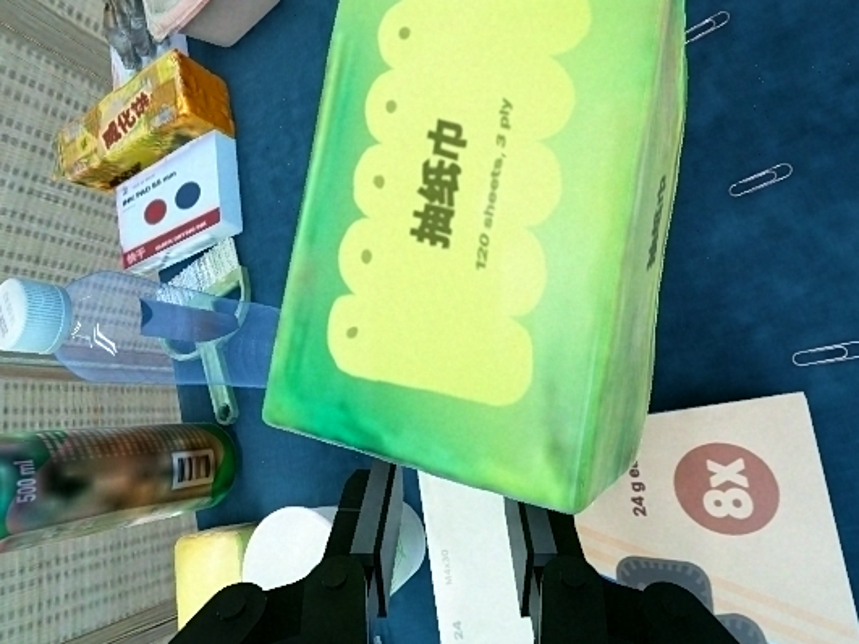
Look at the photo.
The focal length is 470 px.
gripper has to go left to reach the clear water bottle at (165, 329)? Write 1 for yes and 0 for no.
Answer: 1
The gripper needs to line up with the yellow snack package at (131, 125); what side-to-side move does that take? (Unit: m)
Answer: Left by 0.268 m
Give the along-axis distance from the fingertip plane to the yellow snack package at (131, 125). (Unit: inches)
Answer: 13.1 in
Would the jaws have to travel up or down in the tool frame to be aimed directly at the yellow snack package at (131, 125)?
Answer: Up
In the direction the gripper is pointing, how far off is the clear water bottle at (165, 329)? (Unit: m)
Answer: 0.113 m
